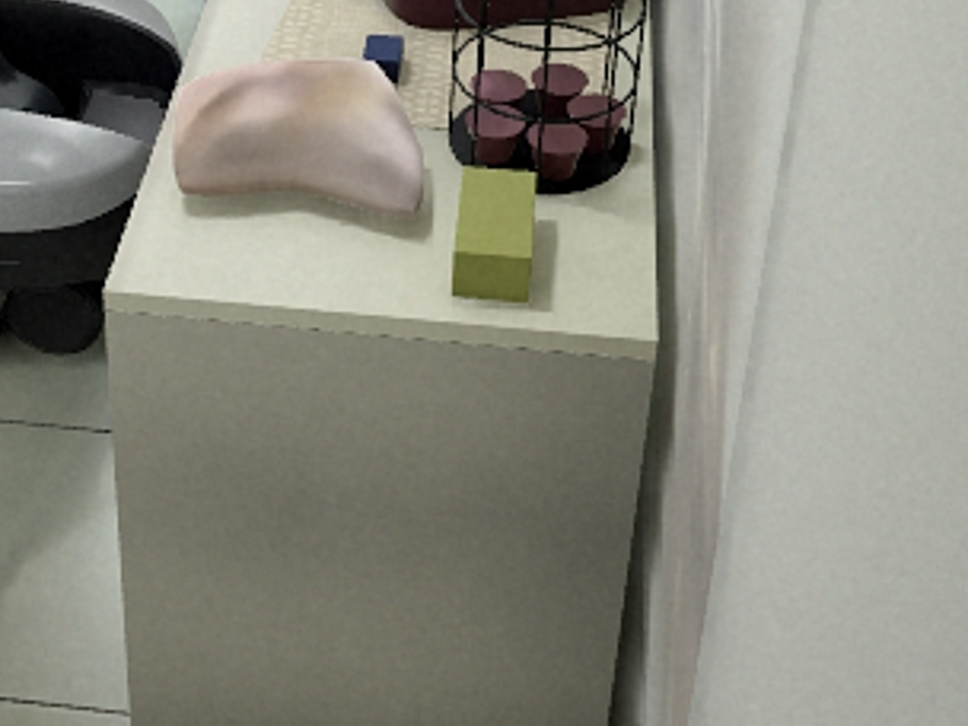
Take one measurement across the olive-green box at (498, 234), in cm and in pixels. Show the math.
True size ≈ 5.5 cm
Edge pixels: (455, 231), (531, 237)
Apparent size = √((531 - 455)² + (237 - 231)²) = 76 px
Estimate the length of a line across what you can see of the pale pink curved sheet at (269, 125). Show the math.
True size ≈ 19.9 cm
Edge pixels: (175, 115), (420, 143)
Apparent size = √((420 - 175)² + (143 - 115)²) = 247 px
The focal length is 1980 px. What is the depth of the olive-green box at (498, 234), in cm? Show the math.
Distance = focal length × true size / apparent size = 1980 × 5.5 / 76 = 143.3 cm
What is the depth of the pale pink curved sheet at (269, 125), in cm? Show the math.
Distance = focal length × true size / apparent size = 1980 × 19.9 / 247 = 159.5 cm
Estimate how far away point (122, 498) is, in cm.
156.7
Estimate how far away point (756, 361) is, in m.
1.01
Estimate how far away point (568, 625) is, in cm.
156.6
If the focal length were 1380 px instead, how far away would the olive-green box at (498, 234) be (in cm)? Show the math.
Distance = focal length × true size / apparent size = 1380 × 5.5 / 76 = 99.9 cm
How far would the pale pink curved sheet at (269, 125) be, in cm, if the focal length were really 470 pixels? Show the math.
Distance = focal length × true size / apparent size = 470 × 19.9 / 247 = 37.9 cm
